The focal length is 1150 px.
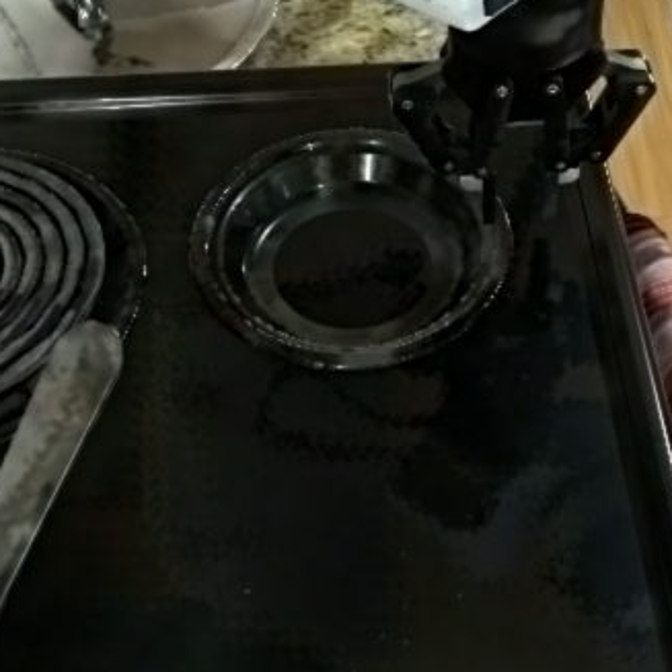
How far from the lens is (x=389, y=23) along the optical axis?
876mm

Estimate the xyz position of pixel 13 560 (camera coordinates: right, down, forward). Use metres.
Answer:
(-0.118, 0.084, 0.452)

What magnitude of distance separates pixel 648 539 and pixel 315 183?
31.5 cm

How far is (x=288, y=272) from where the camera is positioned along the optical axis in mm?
691

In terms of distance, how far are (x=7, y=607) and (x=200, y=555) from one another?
3.39 inches

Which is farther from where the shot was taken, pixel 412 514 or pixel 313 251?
pixel 313 251

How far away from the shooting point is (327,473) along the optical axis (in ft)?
1.881

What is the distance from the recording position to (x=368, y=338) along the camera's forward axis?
0.654 m

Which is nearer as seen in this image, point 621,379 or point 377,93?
point 621,379

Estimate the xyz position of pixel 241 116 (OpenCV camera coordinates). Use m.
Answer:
(-0.058, -0.139, 0.745)

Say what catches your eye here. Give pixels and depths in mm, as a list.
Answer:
- drip pan (336, 167): 724 mm

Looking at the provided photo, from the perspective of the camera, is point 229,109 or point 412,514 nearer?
point 412,514

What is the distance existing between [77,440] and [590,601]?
236 millimetres

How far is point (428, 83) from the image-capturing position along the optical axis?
22.66 inches

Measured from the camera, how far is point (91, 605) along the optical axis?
1.776 ft

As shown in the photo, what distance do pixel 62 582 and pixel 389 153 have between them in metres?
0.323

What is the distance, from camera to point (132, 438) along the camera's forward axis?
1.958ft

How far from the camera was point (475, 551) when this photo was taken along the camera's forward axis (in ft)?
1.768
